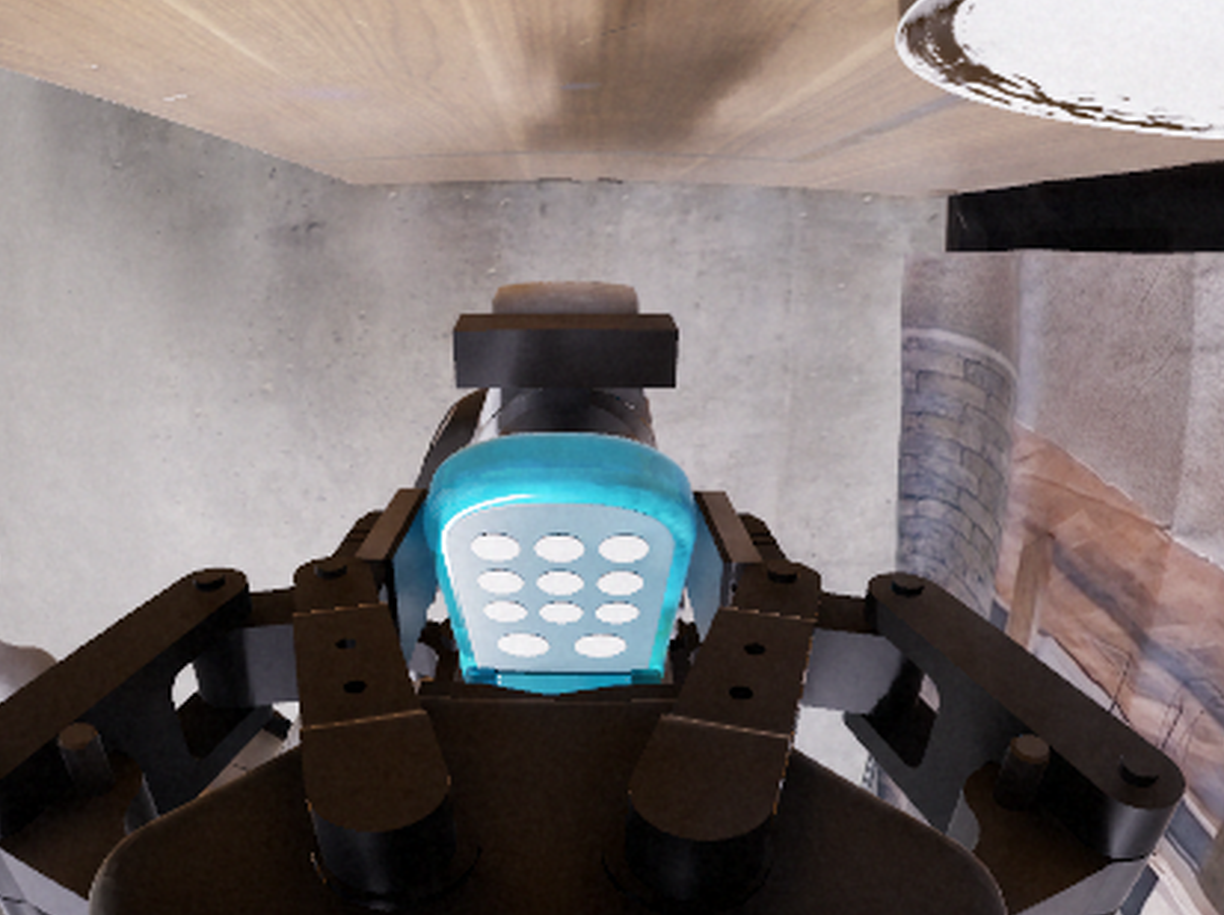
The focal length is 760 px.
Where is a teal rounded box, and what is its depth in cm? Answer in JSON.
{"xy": [585, 558], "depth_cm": 14.3}
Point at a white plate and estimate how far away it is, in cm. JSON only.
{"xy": [1166, 1], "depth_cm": 16.8}
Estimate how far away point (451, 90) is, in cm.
40.9
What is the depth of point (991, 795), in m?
0.069
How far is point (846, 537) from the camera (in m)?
1.005
